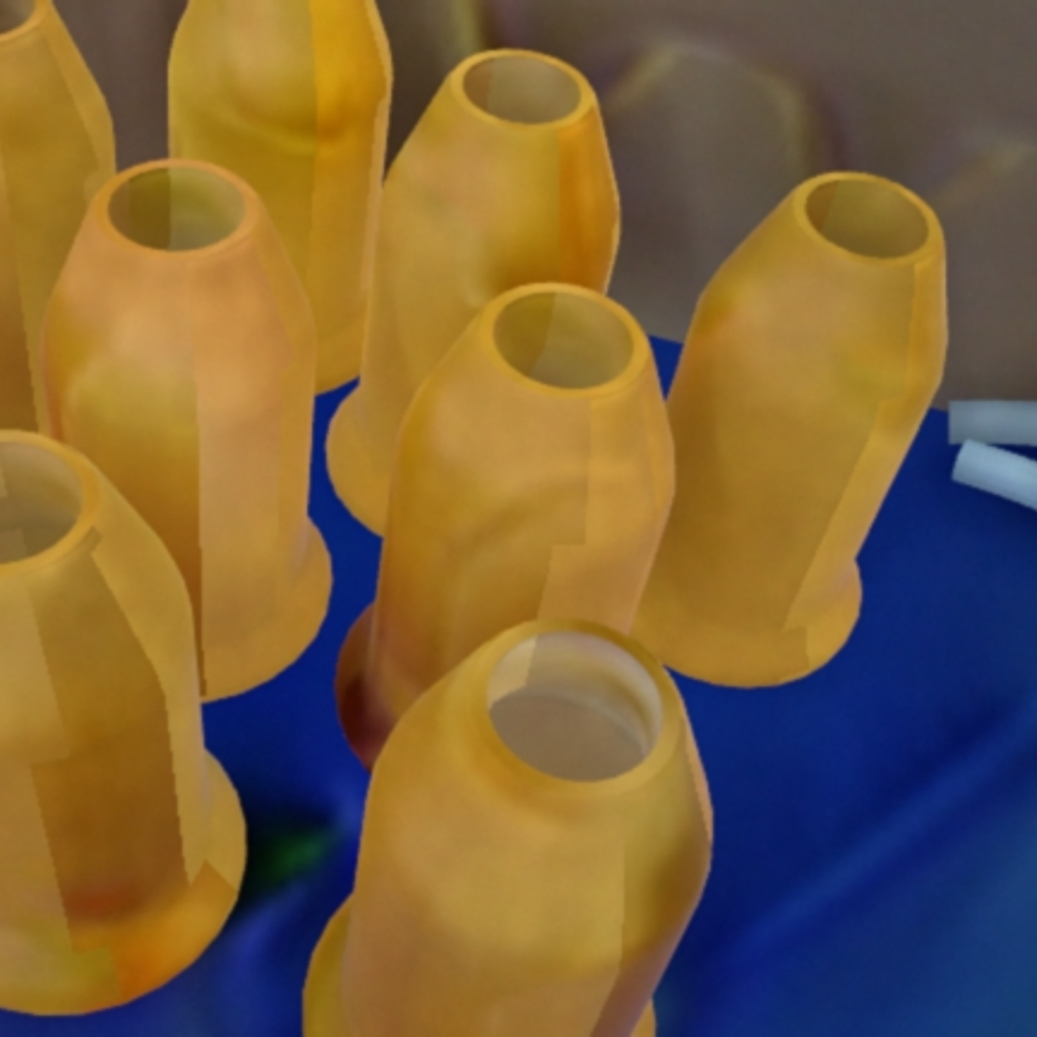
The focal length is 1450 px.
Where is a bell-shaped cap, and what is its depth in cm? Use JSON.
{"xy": [550, 766], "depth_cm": 12.6}
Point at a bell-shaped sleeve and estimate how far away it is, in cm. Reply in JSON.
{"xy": [78, 615], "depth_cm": 10.6}
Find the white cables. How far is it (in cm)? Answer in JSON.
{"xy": [1016, 423], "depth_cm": 19.1}
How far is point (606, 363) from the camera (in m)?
0.129
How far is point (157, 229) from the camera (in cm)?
13.8
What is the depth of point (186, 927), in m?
0.138
